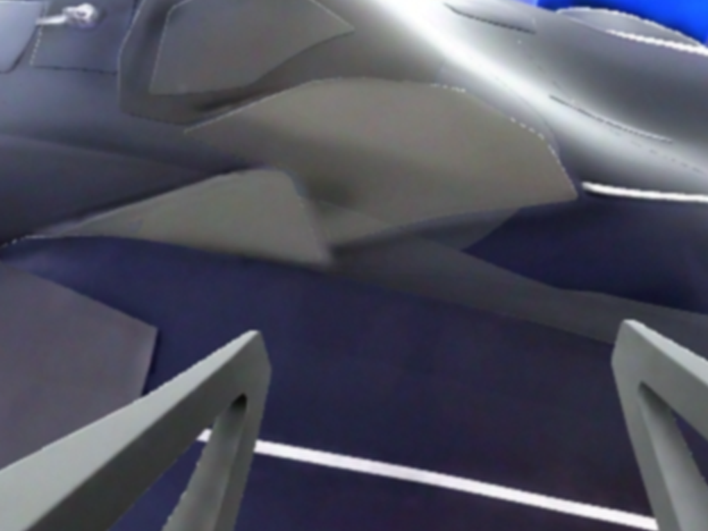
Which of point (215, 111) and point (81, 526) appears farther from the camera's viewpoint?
point (215, 111)

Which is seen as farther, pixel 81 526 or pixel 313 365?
pixel 313 365

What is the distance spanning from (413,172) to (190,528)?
174 mm

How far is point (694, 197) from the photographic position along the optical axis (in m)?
0.259

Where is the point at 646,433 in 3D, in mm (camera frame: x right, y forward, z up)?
(62, 89, -36)

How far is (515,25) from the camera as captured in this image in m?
0.408

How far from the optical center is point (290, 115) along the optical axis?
0.768 ft

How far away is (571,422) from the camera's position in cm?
20.2

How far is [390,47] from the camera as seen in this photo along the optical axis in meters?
0.258

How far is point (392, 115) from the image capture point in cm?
23.5

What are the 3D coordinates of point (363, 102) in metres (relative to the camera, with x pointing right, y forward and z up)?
(0.007, 0.235, 0.082)

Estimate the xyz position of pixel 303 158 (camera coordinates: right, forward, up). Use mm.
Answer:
(-22, 228, 51)

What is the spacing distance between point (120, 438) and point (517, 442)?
17.6 cm

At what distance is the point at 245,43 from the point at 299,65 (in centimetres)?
3.1

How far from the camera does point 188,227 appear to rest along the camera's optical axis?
229 millimetres

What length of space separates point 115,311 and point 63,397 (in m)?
0.042

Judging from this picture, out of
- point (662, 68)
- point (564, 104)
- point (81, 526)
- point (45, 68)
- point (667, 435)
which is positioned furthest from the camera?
point (662, 68)

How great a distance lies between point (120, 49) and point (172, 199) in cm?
9.7

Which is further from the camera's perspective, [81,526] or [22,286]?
[22,286]

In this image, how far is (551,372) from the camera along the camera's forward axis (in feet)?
0.686

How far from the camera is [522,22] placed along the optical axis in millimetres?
414

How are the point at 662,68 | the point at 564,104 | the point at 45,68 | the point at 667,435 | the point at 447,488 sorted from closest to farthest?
the point at 667,435 → the point at 447,488 → the point at 45,68 → the point at 564,104 → the point at 662,68

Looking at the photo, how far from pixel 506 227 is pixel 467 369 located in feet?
0.255
